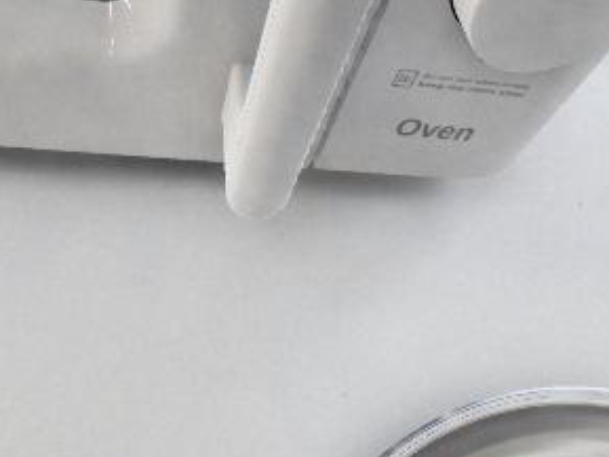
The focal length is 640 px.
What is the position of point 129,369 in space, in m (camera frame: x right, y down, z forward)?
(-0.056, 0.045, 0.201)

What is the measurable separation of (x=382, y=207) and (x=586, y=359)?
9.7 centimetres

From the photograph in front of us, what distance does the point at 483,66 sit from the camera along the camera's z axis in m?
0.199

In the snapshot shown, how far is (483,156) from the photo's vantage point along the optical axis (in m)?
0.240

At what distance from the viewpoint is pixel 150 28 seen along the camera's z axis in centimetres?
17.7

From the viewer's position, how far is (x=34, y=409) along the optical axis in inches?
7.37

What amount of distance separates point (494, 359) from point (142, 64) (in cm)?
16.0

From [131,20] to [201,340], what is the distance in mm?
102

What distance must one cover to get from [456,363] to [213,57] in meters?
0.136

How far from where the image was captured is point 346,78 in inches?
7.85

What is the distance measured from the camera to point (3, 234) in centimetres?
21.3

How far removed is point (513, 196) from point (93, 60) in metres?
0.184

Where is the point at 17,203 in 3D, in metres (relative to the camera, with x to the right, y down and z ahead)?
(-0.101, -0.009, 0.221)

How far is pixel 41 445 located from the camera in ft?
0.599

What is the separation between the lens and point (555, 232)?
10.97 inches

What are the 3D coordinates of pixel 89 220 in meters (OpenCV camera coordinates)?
(-0.077, -0.003, 0.225)

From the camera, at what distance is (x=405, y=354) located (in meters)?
0.230
